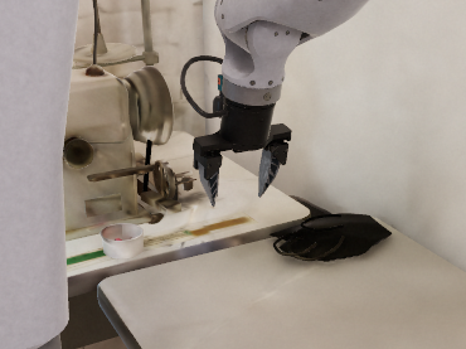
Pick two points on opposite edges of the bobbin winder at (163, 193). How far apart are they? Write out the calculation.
Real span: about 6.8 cm
Endpoints: (156, 209), (174, 172)
Span in the image = sqrt((174 - 156)^2 + (209 - 172)^2) = 41 px
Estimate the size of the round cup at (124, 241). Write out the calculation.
Real span: about 5.9 cm
Endpoints: (102, 241), (143, 241)
Span in the image = 143 - 102 = 41 px
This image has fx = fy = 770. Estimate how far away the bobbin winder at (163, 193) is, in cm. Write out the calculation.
Depth = focal length * real span / span in the image = 770 * 6.8 / 41 = 127.7 cm
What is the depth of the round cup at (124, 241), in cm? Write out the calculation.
Depth = focal length * real span / span in the image = 770 * 5.9 / 41 = 110.8 cm
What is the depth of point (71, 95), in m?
1.109
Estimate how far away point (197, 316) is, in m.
0.996
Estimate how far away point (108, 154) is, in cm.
117.7
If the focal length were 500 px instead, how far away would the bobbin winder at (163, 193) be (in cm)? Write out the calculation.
Depth = focal length * real span / span in the image = 500 * 6.8 / 41 = 82.9 cm
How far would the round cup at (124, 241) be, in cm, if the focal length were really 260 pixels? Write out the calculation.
Depth = focal length * real span / span in the image = 260 * 5.9 / 41 = 37.4 cm
